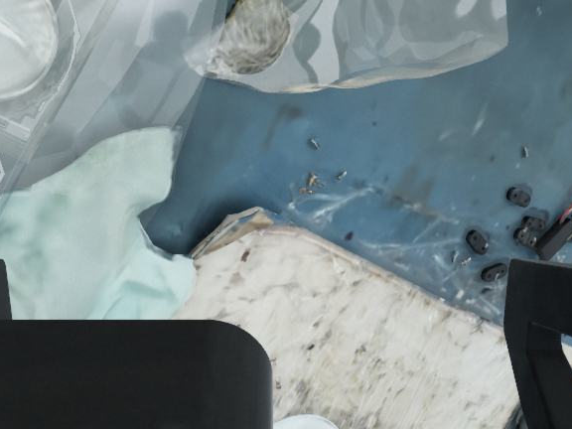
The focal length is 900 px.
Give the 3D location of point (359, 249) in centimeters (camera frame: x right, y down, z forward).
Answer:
(4.5, 2.1, 55.1)

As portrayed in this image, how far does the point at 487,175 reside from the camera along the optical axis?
23.34 inches

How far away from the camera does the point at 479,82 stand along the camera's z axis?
0.564 meters

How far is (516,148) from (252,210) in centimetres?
21.5

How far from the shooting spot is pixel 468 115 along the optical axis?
568mm

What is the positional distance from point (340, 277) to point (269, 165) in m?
0.091

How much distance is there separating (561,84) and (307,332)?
24.2cm

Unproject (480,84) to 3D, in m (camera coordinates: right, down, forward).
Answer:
(0.121, -0.081, 0.565)

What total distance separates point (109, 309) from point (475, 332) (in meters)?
0.285

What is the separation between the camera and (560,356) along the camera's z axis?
149 millimetres

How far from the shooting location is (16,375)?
0.076 metres

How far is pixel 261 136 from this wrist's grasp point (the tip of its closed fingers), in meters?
0.329

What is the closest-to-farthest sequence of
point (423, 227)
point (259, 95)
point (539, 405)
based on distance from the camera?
1. point (539, 405)
2. point (259, 95)
3. point (423, 227)

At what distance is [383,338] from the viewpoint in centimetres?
58.0

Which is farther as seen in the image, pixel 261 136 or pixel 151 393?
pixel 261 136

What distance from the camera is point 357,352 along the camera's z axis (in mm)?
571

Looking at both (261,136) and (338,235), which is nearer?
(261,136)

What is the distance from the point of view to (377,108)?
526 millimetres

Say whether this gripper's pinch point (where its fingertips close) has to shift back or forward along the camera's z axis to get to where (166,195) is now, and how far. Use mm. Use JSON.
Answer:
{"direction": "forward", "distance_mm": 281}

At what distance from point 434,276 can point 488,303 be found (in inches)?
2.42

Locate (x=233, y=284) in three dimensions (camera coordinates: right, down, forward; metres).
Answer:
(-0.029, 0.039, 0.502)

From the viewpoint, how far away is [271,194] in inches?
19.78

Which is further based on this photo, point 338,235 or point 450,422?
point 450,422

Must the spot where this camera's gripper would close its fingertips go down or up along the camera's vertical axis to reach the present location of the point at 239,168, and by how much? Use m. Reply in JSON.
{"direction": "up", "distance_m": 0.039}

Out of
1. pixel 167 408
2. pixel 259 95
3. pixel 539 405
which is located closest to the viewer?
pixel 167 408

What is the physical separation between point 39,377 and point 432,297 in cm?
53.3

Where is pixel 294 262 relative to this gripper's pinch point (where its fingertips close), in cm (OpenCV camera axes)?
(1.0, 1.4, 35.8)
